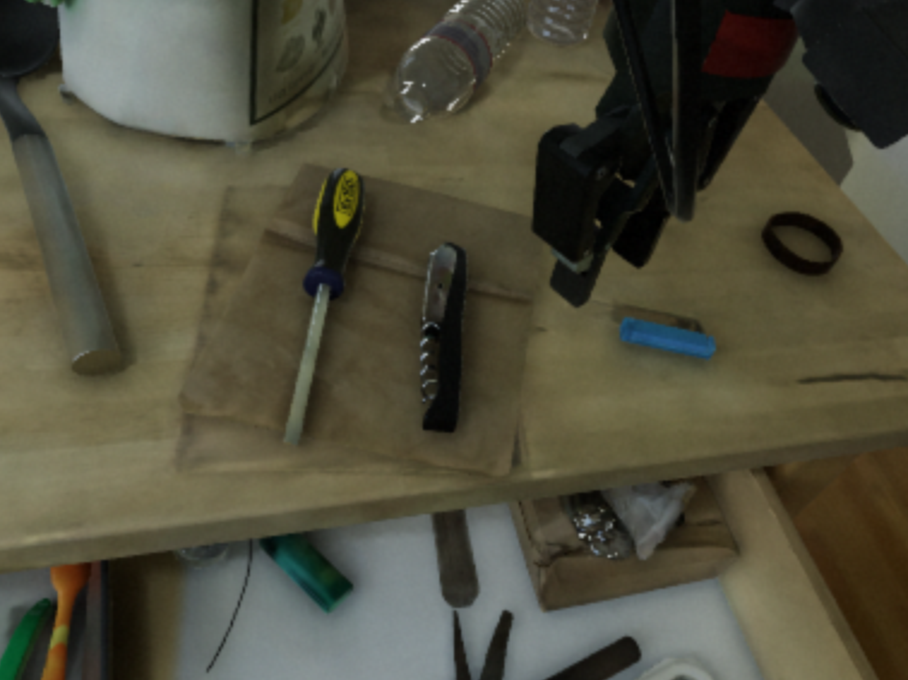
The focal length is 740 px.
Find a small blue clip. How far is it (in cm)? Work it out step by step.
Location: (642, 335)
Endpoints: (619, 328), (715, 348)
Size in pixels = √((715 - 619)² + (348 - 328)²) = 98 px
Real size ≈ 5.9 cm
Distance from the camera = focal length · real size / size in pixels = 740 · 5.9 / 98 = 44.6 cm
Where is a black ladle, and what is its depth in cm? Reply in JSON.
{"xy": [15, 42], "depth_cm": 50.6}
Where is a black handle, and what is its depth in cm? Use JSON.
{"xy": [623, 652], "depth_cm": 49.2}
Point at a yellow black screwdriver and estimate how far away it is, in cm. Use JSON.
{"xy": [330, 210], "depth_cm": 42.6}
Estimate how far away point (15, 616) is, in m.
0.446
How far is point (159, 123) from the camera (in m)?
0.464
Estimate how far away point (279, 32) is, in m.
0.439
